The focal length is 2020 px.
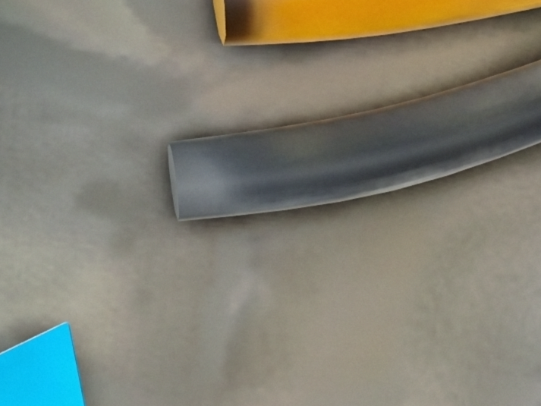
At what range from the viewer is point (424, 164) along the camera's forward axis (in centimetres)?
39.9

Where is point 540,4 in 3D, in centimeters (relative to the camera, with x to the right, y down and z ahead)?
(5.5, -4.1, 41.4)

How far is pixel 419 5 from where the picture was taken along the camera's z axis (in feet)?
1.328

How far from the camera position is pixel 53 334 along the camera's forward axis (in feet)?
1.191

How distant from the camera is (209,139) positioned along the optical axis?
39.7cm

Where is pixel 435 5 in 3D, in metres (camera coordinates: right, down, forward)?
(0.033, -0.040, 0.405)

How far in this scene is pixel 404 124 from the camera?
1.308 ft

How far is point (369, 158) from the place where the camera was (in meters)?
0.396

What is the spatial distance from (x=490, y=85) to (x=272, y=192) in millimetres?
50

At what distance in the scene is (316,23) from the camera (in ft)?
1.321

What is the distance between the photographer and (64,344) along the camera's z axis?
36.3cm

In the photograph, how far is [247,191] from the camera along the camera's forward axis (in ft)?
1.289

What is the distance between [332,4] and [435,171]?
0.127ft

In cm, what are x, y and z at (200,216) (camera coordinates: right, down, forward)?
(-1.4, 0.3, 39.6)
